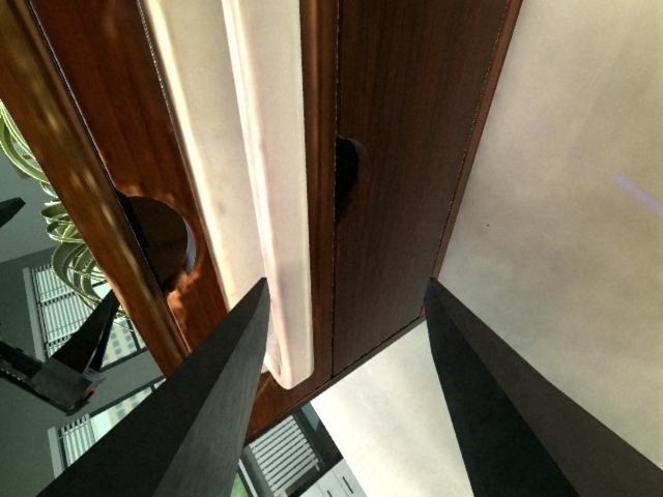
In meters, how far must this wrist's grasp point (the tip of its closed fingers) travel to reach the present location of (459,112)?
0.136

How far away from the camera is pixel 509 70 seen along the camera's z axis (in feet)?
0.579

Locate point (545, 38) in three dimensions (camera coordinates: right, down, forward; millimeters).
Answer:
(106, -104, 158)

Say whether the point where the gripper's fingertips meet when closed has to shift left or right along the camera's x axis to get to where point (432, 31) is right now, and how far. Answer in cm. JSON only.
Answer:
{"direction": "right", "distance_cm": 3.8}

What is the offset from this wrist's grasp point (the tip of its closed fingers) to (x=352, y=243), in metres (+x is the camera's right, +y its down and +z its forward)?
(0.007, -0.016, 0.081)

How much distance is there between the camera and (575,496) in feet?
0.146

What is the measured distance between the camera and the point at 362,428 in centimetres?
57.4

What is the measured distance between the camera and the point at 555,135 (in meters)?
0.170

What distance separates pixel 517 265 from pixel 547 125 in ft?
0.294

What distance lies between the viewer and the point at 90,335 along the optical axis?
22.2 centimetres

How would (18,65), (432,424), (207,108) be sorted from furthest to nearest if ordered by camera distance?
(432,424), (207,108), (18,65)

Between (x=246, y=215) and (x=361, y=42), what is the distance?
7.7 cm

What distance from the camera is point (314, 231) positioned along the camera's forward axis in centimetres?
15.3

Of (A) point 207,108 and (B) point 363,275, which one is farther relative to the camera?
(B) point 363,275

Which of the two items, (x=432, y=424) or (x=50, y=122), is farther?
(x=432, y=424)

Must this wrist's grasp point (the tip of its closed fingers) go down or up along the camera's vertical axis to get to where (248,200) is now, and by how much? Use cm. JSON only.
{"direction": "up", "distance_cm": 3.2}

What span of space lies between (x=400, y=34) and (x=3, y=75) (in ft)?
0.403

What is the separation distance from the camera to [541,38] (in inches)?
6.29

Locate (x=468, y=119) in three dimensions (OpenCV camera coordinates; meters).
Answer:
(0.080, -0.075, 0.185)

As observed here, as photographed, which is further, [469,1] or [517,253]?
[517,253]

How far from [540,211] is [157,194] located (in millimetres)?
201

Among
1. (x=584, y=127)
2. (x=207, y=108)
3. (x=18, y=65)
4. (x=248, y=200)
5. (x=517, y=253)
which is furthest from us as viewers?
(x=517, y=253)

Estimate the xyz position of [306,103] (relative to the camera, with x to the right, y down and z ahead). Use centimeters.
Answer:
(-0.9, -5.3, 11.6)

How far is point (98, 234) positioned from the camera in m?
0.096

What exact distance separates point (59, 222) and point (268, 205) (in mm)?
646

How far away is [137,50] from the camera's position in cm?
8.0
